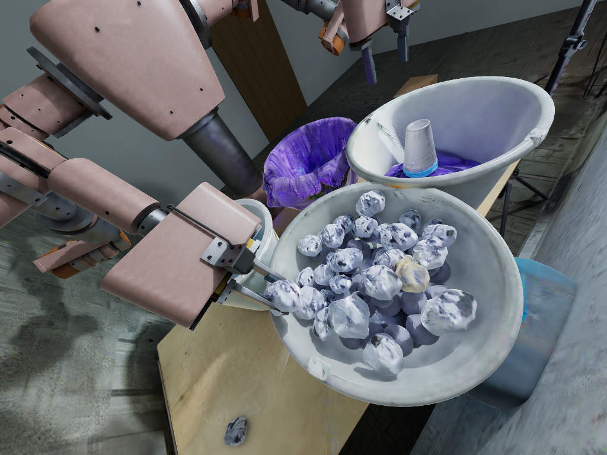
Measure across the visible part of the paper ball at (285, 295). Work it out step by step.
True size ≈ 3.9 cm
Opposite edges: (269, 300), (300, 291)
Size in pixels = sqrt((300 - 269)^2 + (300 - 291)^2) = 32 px
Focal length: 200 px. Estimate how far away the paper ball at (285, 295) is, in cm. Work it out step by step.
Depth = focal length * true size / size in pixels = 200 * 3.9 / 32 = 24.4 cm
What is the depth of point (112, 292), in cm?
17.6
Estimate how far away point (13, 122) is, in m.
0.457
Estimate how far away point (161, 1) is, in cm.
47.4
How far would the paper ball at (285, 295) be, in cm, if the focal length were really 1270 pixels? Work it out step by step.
Depth = focal length * true size / size in pixels = 1270 * 3.9 / 32 = 154.8 cm
